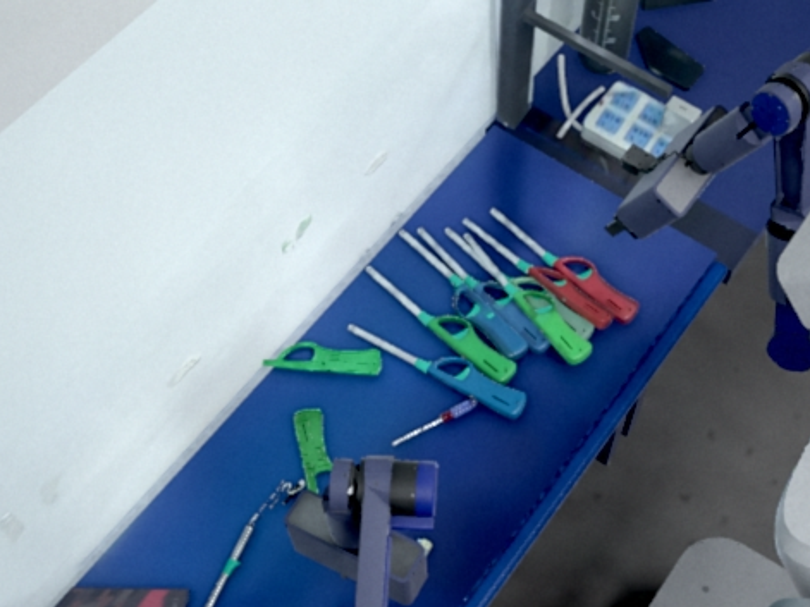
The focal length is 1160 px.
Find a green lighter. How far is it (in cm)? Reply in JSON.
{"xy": [542, 317], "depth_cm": 160.1}
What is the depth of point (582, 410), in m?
1.577
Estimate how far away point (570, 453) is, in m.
1.547
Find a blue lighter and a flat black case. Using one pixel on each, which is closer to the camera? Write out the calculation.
Blue lighter: at (518, 344), depth ≈ 159.4 cm
Flat black case: at (669, 62), depth ≈ 188.8 cm
Depths: 159.4 < 188.8
Closer to the camera: blue lighter
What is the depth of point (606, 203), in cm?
173.6
